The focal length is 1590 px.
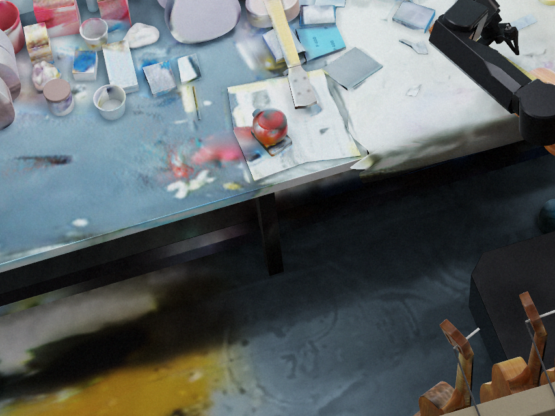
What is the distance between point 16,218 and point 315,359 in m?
1.126

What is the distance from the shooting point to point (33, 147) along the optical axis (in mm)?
4530

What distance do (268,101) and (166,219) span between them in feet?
1.524

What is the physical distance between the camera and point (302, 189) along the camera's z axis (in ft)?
16.620

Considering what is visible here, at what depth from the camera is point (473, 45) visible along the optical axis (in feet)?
13.370

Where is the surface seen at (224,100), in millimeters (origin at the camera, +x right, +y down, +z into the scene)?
(-151, -309, 4573)

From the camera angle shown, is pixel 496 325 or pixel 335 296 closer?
pixel 496 325

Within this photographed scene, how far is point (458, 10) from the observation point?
4166mm

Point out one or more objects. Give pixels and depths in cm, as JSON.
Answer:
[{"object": "white box", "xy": [125, 78], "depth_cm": 459.4}, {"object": "small white cup", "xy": [112, 110], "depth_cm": 450.4}, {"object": "pale ukulele", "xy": [277, 17], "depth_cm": 460.3}]

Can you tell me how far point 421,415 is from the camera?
140.30 inches

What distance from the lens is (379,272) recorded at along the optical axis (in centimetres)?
515.1

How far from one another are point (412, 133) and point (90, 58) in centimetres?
96.3

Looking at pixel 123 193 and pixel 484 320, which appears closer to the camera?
pixel 123 193

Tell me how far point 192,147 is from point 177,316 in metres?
0.813

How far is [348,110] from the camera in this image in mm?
4529

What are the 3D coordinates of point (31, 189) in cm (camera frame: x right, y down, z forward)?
(-68.9, -5.2, 445.6)

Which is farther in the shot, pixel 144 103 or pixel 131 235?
pixel 131 235

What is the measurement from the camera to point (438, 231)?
5.217 m
